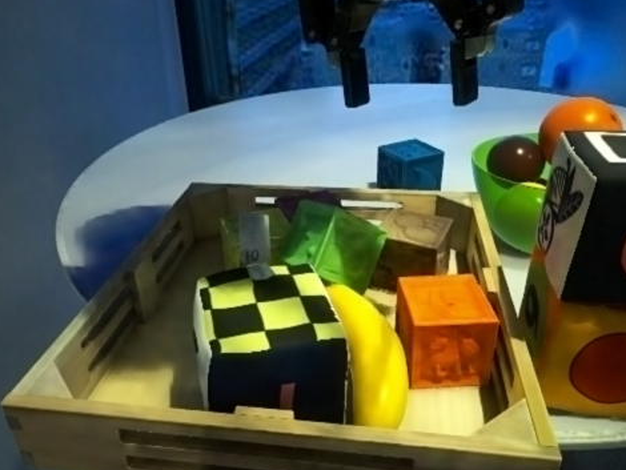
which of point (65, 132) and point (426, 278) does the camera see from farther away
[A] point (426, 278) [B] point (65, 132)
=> B
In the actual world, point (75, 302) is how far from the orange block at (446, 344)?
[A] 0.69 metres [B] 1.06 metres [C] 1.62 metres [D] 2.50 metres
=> B
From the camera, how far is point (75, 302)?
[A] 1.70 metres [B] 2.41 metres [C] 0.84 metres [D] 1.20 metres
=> D
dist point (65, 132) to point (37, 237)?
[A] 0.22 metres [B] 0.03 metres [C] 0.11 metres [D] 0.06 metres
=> A
